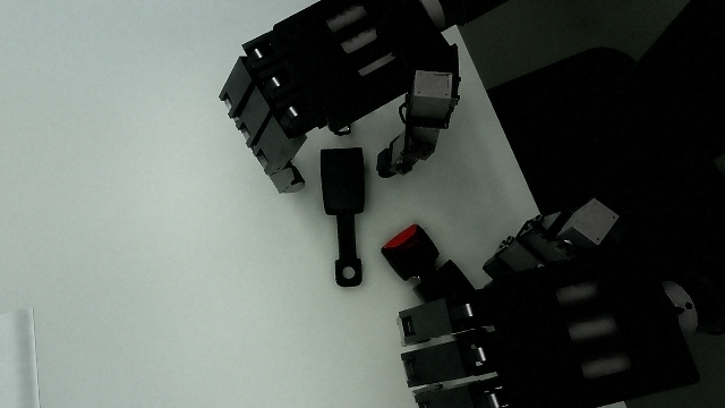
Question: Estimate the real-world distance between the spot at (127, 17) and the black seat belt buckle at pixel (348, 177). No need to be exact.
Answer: 39 cm

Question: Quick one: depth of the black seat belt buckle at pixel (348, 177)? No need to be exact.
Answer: 56 cm

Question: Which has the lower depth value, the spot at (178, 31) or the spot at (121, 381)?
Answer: The spot at (121, 381)

